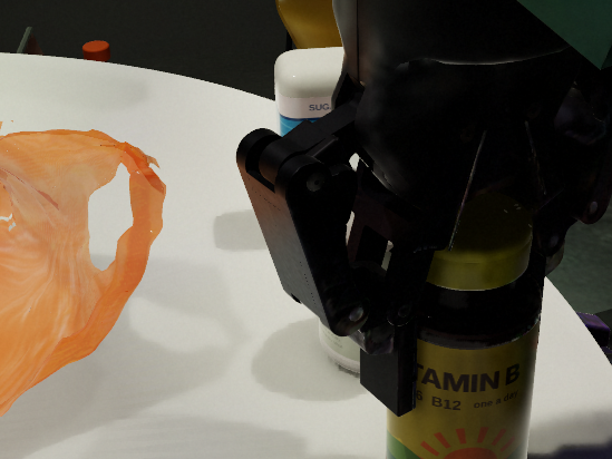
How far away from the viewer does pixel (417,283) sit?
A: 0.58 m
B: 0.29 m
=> B: 0.29 m
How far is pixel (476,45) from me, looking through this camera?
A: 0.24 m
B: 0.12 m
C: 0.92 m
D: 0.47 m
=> A: 0.24 m
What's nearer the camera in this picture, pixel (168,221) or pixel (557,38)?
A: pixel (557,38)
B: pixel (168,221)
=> A: pixel (557,38)
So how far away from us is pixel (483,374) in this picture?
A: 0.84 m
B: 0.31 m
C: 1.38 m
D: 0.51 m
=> B: 0.31 m
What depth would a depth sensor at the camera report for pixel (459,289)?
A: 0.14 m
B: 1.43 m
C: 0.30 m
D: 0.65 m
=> C: 0.30 m
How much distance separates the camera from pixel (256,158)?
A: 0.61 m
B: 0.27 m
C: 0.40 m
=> B: 0.27 m
